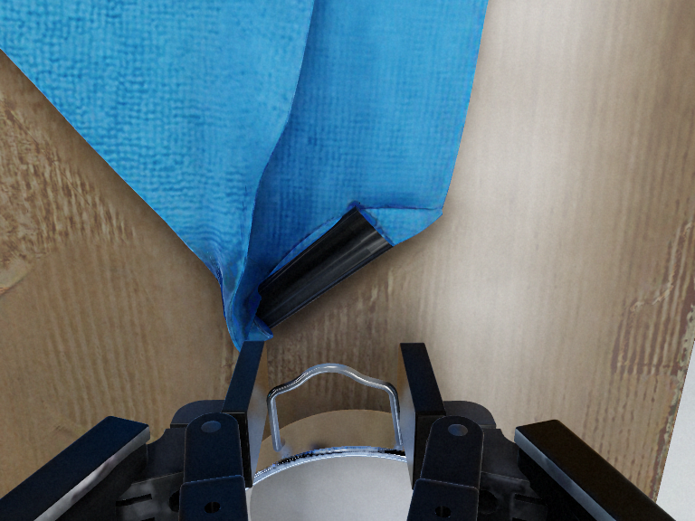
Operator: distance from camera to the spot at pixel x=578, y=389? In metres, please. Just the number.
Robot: 0.223
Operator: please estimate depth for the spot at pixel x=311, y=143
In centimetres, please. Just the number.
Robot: 18.8
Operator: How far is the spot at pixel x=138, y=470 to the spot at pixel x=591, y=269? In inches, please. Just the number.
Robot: 6.0
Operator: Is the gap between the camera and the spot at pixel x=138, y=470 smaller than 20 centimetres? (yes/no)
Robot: Yes.
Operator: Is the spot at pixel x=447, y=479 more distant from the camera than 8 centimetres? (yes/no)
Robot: Yes.
